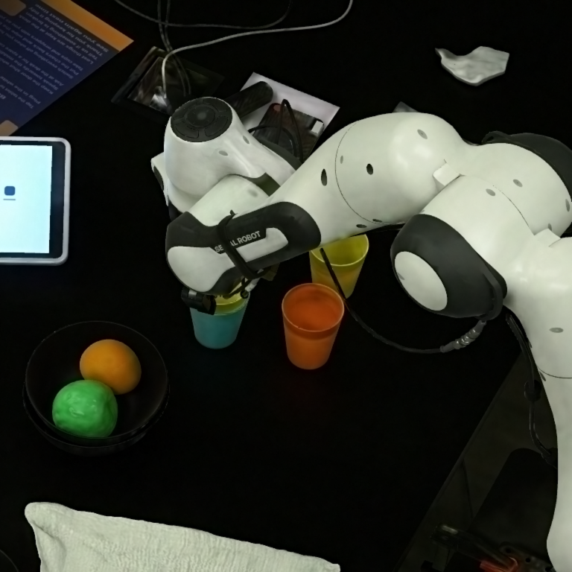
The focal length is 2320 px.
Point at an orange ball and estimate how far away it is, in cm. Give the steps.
Location: (122, 362)
Opposite edges: (85, 351), (139, 379)
Span in the image = √((139 − 85)² + (379 − 351)²) = 61 px
Real span ≈ 7.5 cm
Depth = focal length × real span ÷ span in the image = 2320 × 7.5 ÷ 61 = 285.2 cm
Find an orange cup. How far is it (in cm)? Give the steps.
Location: (317, 315)
Opposite edges: (312, 283), (312, 369)
Span in the image = 369 − 283 = 86 px
Real span ≈ 11.0 cm
Depth = focal length × real span ÷ span in the image = 2320 × 11.0 ÷ 86 = 296.7 cm
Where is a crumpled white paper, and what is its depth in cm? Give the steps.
Location: (487, 65)
Opposite edges: (443, 68), (506, 64)
Span in the image = √((506 − 443)² + (68 − 64)²) = 63 px
Real span ≈ 9.1 cm
Depth = focal length × real span ÷ span in the image = 2320 × 9.1 ÷ 63 = 335.1 cm
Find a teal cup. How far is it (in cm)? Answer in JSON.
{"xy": [215, 336], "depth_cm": 291.5}
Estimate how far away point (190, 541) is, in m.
2.75
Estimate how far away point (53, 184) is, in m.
3.03
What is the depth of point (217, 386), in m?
2.90
